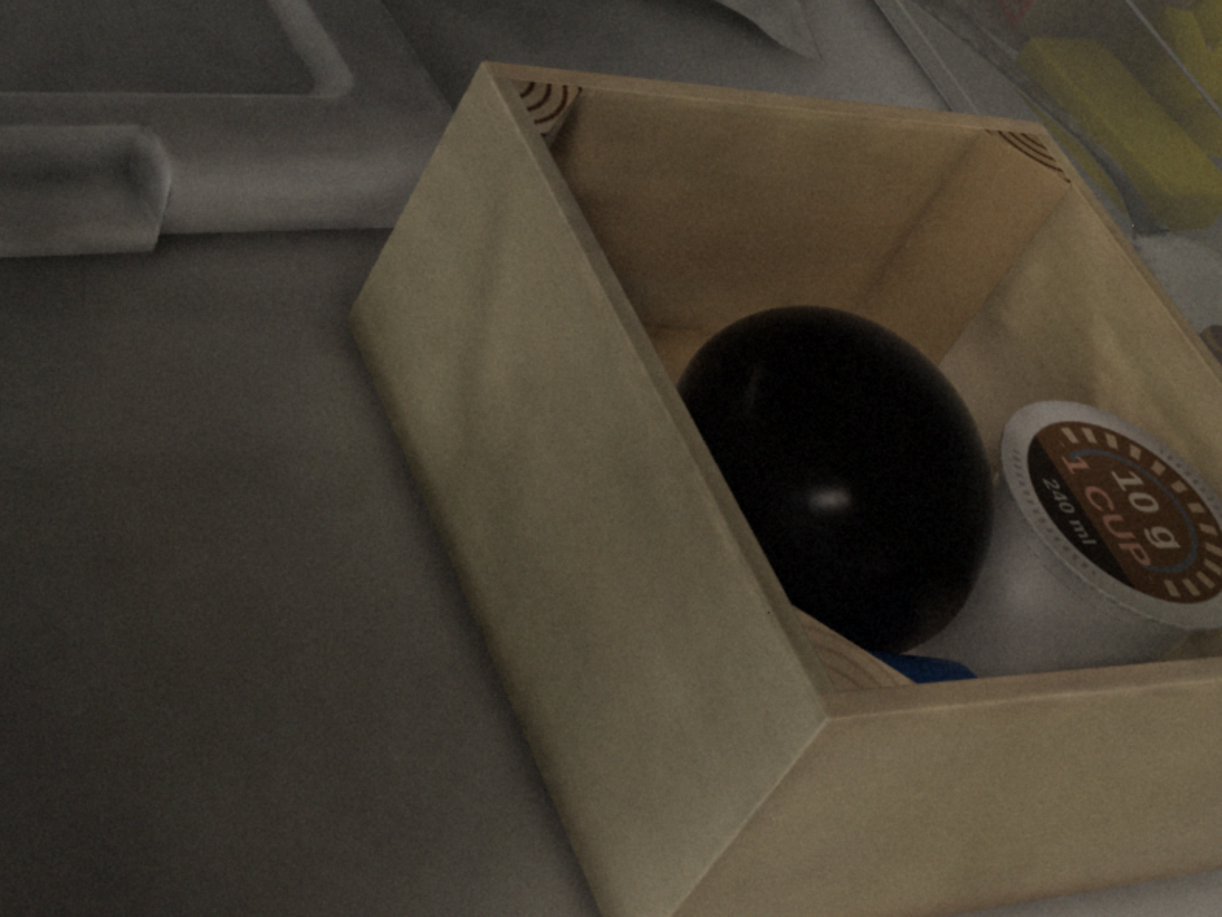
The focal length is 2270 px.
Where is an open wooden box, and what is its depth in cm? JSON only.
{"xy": [655, 704], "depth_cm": 32.7}
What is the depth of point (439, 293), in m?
0.384
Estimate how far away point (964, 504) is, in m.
0.363
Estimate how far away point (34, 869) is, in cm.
30.1
